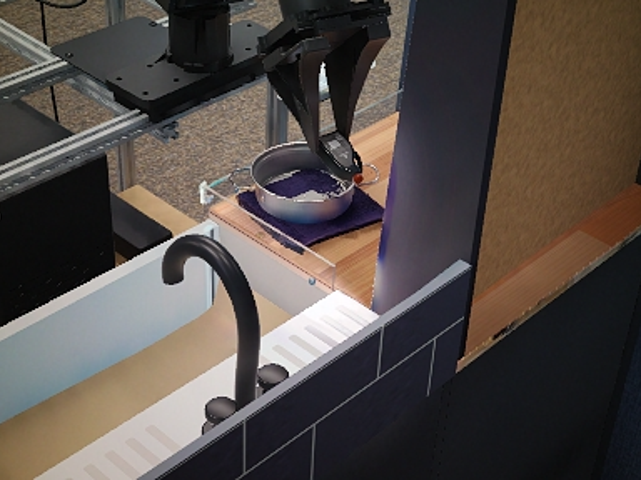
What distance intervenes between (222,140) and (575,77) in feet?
4.13

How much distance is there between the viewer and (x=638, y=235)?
1090 millimetres

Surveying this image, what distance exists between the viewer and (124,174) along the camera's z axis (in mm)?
1674

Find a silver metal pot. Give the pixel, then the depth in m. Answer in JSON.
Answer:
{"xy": [287, 155], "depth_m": 1.075}

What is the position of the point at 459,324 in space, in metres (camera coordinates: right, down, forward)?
(0.103, 0.062, 0.867)

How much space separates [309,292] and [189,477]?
12.79 inches

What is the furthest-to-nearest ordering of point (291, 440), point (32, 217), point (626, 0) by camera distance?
point (32, 217) > point (626, 0) > point (291, 440)

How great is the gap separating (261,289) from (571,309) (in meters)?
0.28

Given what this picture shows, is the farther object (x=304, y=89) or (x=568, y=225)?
(x=568, y=225)

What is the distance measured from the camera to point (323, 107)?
2233mm

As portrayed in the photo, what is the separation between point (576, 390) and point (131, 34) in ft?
2.02

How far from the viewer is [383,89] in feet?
7.55

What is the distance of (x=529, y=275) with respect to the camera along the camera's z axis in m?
0.99

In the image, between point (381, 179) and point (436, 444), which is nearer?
point (436, 444)

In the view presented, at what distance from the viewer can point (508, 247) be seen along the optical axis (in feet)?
3.17

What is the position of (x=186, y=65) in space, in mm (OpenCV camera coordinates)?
(-136, -176, 1193)

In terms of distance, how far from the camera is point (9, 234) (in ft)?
4.00

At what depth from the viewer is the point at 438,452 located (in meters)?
0.97
